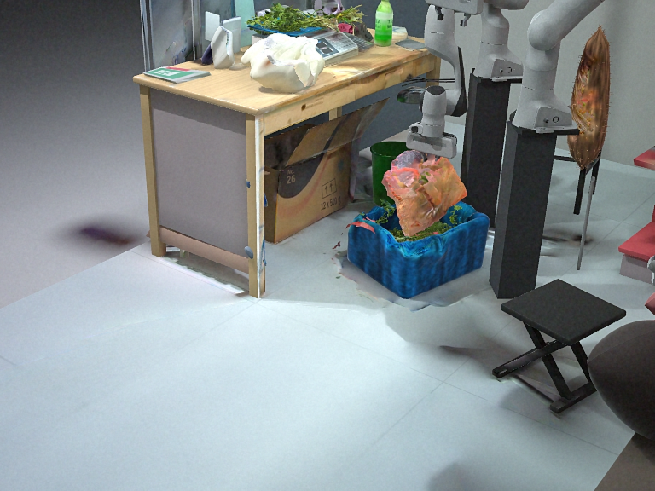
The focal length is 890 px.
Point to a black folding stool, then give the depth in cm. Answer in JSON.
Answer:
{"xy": [577, 306], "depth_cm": 280.2}

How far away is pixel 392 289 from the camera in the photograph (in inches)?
133.71

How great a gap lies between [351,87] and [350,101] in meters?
0.053

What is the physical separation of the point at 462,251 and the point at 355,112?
72.8 centimetres

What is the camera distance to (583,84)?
3226mm

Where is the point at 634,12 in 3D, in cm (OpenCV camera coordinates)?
(151.8, -115.2, 440.3)

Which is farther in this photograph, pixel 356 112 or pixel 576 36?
pixel 576 36

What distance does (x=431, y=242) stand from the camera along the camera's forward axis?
10.866 feet

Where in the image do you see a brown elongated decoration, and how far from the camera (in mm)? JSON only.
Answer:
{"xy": [587, 149], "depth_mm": 3323}

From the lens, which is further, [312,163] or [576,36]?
[576,36]

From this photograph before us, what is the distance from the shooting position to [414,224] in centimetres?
335.1

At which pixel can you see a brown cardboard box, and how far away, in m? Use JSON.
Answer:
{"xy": [307, 171], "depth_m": 3.759}

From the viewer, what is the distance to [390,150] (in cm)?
418.6

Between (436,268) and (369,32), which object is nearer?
(436,268)

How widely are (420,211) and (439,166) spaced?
0.662 ft

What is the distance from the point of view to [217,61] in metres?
3.415

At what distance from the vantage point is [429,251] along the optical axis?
329.8 cm

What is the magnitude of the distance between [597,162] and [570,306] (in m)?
1.646

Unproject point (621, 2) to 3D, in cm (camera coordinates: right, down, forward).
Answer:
(145.8, -120.9, 442.5)

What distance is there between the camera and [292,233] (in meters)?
3.835
